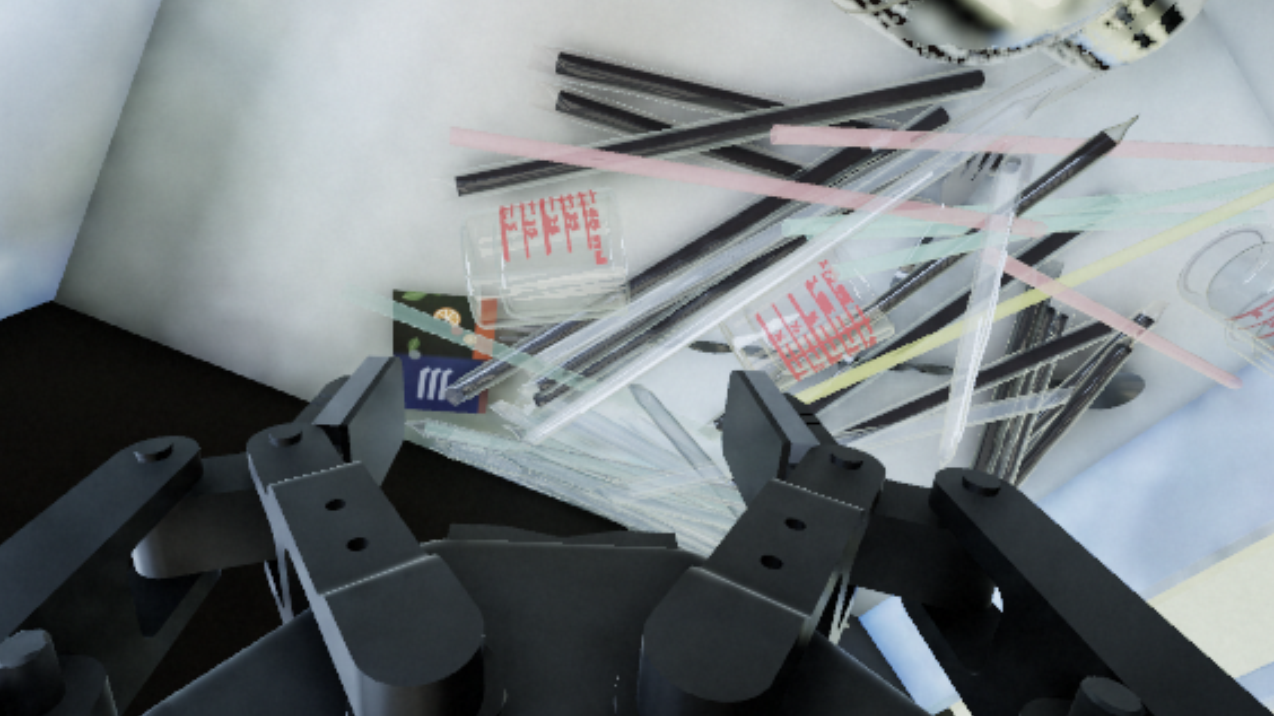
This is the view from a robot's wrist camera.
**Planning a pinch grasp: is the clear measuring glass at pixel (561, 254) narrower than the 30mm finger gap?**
no

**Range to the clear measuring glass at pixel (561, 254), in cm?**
20.1cm

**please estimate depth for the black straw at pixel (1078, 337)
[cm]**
28.2cm

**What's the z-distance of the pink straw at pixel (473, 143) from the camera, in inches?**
8.0in

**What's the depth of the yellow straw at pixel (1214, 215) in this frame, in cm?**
25.4cm

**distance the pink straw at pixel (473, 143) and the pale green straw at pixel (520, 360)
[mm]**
85mm

